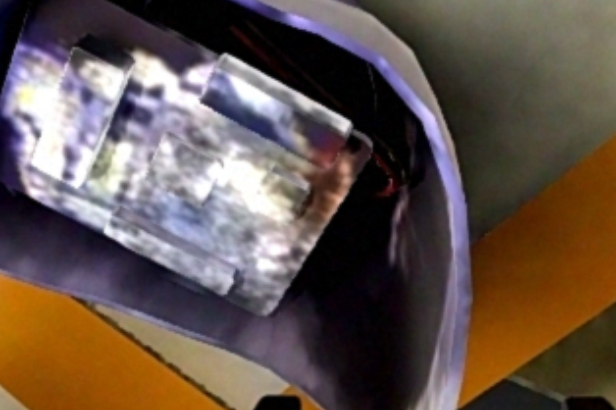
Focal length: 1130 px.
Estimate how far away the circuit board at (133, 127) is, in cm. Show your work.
Actual span ≈ 5.3 cm
Opposite edges: (9, 63), (325, 227)
Span in pixels = √((325 − 9)² + (227 − 63)²) = 356 px
Depth = focal length × actual span ÷ span in pixels = 1130 × 5.3 ÷ 356 = 16.8 cm
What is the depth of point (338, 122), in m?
0.16
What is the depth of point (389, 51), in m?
0.15
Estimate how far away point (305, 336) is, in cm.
19.7
